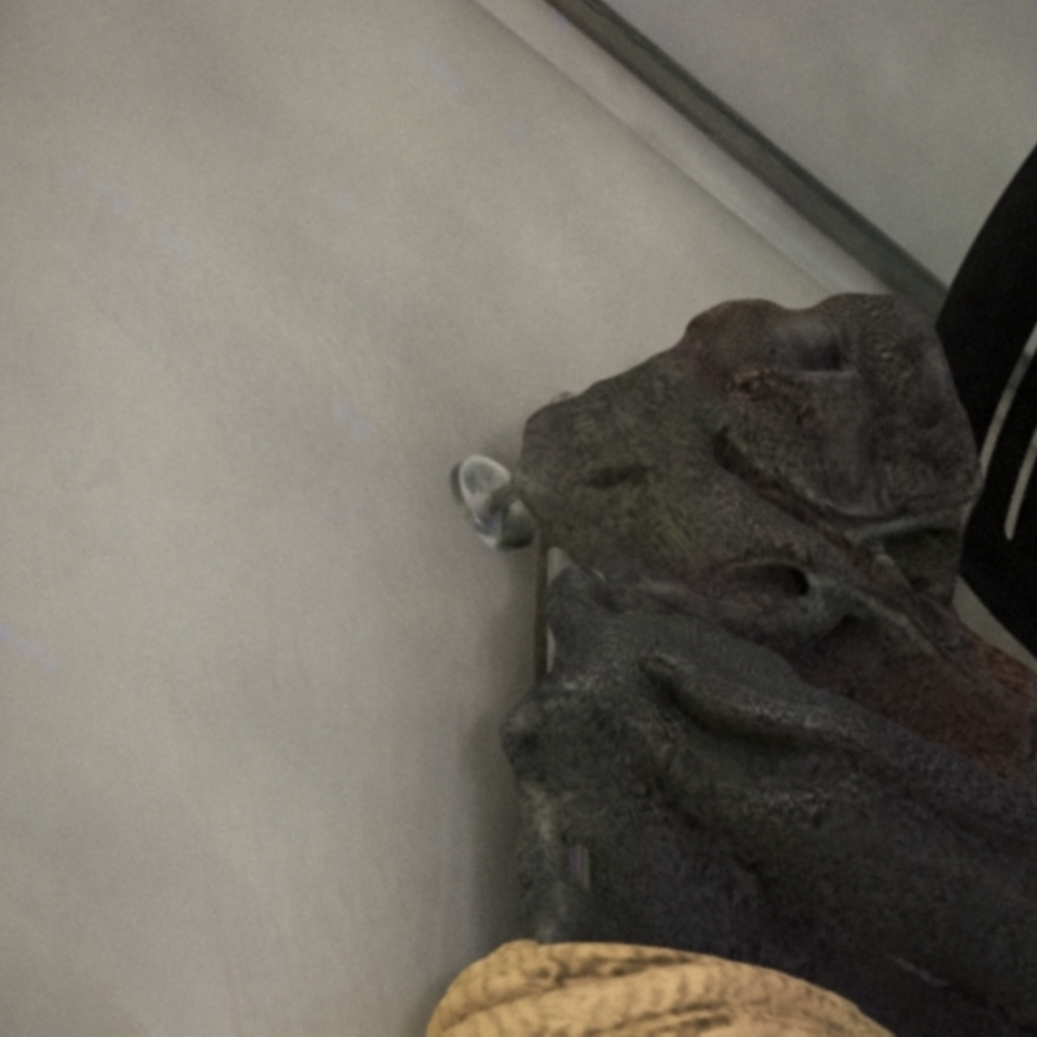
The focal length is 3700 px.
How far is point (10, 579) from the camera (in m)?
1.548
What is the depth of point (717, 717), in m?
1.649
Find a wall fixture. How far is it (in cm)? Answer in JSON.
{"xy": [507, 515], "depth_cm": 185.5}
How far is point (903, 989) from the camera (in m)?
1.715
